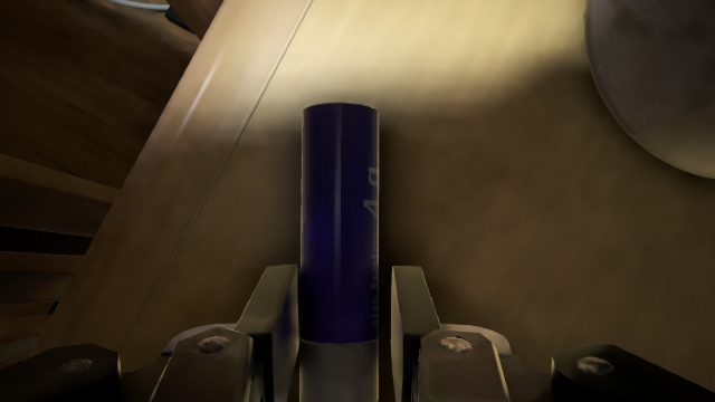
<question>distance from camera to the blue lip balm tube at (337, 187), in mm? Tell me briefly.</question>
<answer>I'd say 113 mm.</answer>
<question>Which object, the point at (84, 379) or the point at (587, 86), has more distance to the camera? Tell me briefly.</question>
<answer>The point at (587, 86) is farther.</answer>
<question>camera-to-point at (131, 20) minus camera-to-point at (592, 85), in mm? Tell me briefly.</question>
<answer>By about 795 mm.</answer>
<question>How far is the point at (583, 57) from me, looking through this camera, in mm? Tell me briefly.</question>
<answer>The point at (583, 57) sits about 134 mm away.</answer>
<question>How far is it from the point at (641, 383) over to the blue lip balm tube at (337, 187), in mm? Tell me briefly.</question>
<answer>Close to 66 mm.</answer>
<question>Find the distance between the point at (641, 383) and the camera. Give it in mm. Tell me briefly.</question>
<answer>69 mm.</answer>
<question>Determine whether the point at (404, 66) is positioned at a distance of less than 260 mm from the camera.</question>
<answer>Yes.</answer>
